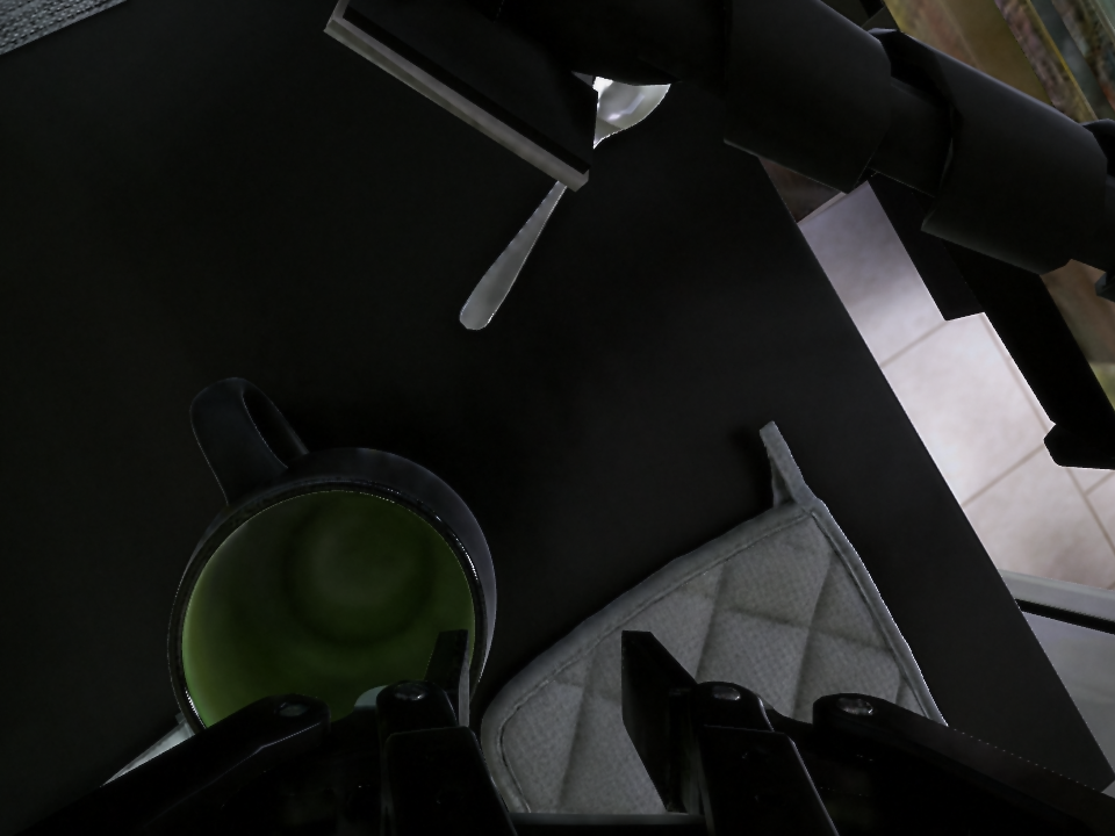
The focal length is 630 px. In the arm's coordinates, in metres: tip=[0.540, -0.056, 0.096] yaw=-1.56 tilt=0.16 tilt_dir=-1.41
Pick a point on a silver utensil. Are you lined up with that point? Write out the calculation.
Silver utensil: at (506, 271)
Spot straight below the gripper: (496, 601)
Error right in the picture ≈ 0.016 m
Error up in the picture ≈ 0.138 m
Picture right, in the arm's axes = (cos(yaw), sin(yaw)) = (cos(-1.56), sin(-1.56)) = (0.011, -1.000)
Picture up, in the arm's axes = (-sin(yaw), cos(yaw)) = (1.000, 0.011)
Move = error right × picture right + error up × picture up = 0.016 × (0.011, -1.000) + 0.138 × (1.000, 0.011) = (0.138, -0.014) m
New position = tip + move = (0.540, -0.056) + (0.138, -0.014) = (0.678, -0.070) m
Distance to move = √(0.138² + (-0.014)²) = 0.139 m
Lined up (within 0.02 m)? 0.139 ≥ 0.02, so no
